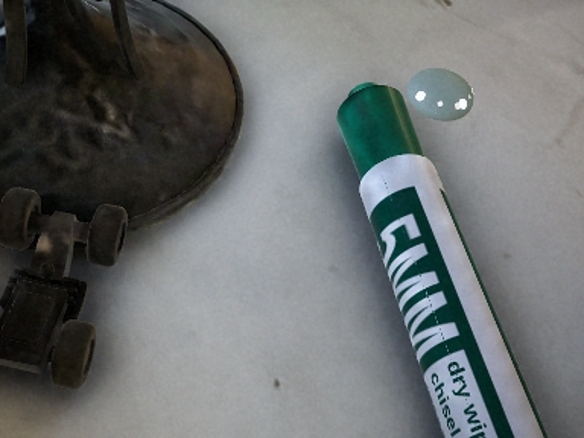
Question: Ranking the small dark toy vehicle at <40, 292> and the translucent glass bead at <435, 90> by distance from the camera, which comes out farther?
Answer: The translucent glass bead.

